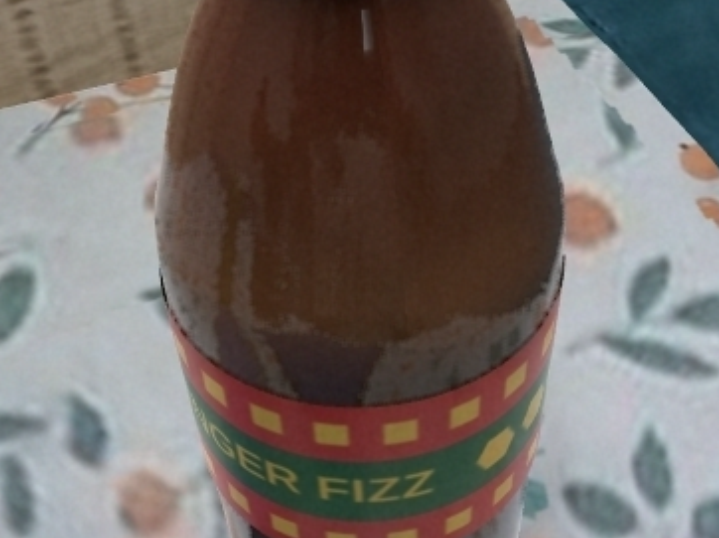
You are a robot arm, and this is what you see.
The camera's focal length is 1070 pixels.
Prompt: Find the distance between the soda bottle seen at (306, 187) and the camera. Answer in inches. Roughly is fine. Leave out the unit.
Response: 5

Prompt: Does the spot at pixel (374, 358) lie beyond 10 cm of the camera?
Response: Yes

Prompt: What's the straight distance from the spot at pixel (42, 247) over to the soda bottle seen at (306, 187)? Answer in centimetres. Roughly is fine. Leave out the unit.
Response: 30

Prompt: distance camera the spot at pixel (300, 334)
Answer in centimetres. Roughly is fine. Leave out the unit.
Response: 14

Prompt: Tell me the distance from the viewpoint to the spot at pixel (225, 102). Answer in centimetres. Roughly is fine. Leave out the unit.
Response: 13

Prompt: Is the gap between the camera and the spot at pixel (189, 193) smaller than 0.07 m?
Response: No

